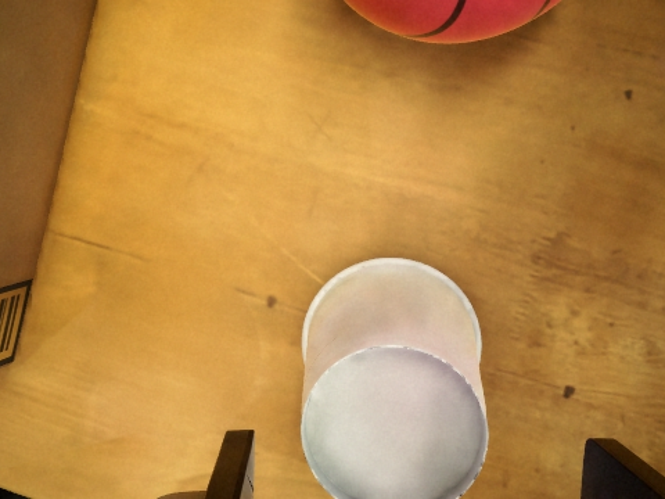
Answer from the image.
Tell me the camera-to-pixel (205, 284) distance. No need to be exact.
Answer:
Along the camera's viewing axis, pixel (205, 284) is 0.30 m out.
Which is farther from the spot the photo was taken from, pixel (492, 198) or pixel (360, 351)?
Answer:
Of pixel (492, 198) and pixel (360, 351), the more remote from the camera is pixel (492, 198).
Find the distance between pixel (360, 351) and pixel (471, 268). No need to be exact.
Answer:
The direct distance between pixel (360, 351) and pixel (471, 268) works out to 0.12 m.
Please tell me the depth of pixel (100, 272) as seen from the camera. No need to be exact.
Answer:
Relative to the camera, pixel (100, 272) sits at a depth of 0.31 m.
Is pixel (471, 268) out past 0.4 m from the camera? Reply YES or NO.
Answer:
NO.
